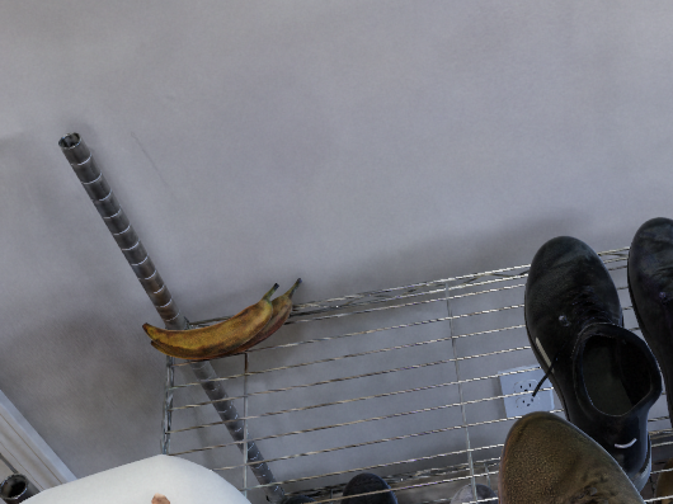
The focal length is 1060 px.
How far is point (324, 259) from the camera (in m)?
1.26
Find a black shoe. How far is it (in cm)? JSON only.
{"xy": [570, 344], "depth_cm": 108.0}
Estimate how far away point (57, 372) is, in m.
1.34
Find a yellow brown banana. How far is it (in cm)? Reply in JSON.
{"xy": [198, 344], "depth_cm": 117.5}
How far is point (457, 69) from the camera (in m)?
1.07
